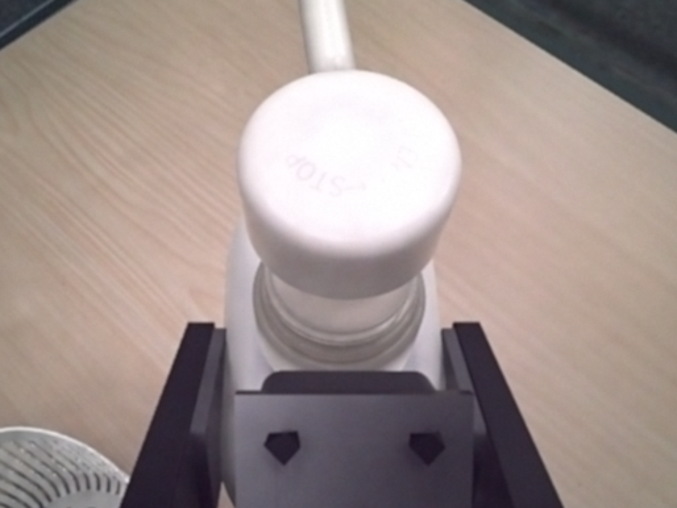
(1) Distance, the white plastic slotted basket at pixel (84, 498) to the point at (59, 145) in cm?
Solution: 27.1 cm
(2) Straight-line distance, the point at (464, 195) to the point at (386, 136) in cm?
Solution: 42.0 cm
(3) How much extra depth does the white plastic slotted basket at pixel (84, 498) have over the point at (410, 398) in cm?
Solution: 31.2 cm
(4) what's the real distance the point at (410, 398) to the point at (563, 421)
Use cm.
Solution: 38.4 cm
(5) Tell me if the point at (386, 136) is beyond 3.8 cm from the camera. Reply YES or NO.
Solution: YES
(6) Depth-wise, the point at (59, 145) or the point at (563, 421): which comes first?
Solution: the point at (563, 421)
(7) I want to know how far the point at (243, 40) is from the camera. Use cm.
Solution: 56.6 cm
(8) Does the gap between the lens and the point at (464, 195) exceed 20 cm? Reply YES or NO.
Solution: YES
